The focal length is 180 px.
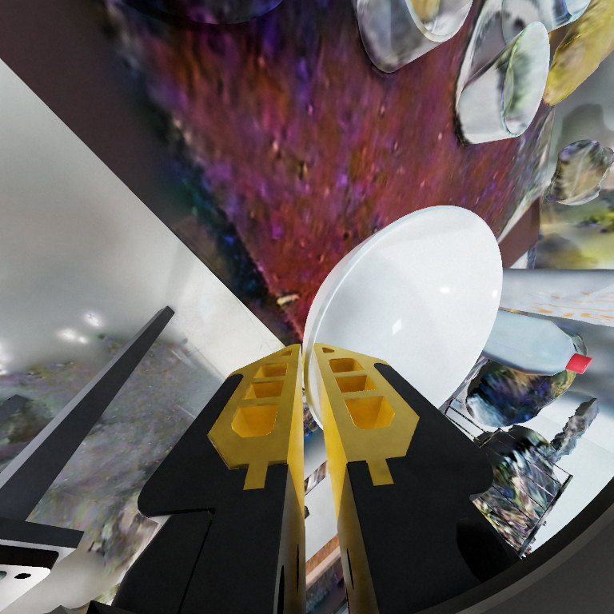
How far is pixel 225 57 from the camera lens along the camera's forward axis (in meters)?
0.137

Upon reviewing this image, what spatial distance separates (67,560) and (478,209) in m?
1.907

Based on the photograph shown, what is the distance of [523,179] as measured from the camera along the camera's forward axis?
1.145ft

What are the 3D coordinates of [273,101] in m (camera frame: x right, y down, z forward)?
(-0.029, -0.179, 0.156)

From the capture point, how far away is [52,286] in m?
0.638

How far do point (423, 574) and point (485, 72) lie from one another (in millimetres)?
401

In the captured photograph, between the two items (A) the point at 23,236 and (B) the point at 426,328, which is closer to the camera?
(B) the point at 426,328

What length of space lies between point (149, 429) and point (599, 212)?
68.67 inches

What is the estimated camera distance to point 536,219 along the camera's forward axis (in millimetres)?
422

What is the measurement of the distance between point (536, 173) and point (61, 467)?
959 mm

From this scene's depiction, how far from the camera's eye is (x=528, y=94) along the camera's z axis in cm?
22.9

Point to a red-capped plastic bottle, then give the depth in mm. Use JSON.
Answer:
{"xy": [512, 336], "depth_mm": 360}

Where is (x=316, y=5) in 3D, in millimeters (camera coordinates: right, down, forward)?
(8, -251, 149)

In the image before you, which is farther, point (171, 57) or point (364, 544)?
point (171, 57)

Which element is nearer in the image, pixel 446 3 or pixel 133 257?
pixel 446 3

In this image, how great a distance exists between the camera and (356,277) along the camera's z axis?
130mm

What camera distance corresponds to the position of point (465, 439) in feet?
0.116

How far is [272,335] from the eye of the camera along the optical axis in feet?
3.407
